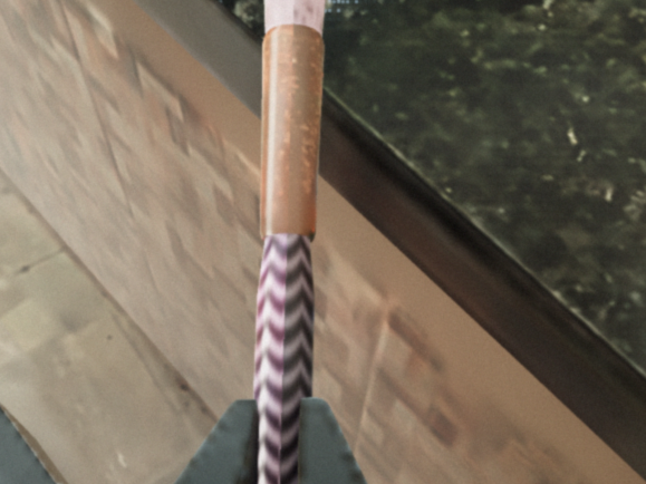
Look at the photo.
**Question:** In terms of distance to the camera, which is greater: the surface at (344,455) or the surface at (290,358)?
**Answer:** the surface at (290,358)

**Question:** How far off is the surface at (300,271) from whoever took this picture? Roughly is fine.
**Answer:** about 0.11 m

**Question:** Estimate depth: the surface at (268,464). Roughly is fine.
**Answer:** about 0.10 m

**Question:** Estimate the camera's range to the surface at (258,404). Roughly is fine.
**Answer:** about 0.11 m

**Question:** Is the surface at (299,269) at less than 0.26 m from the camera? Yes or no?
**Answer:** yes

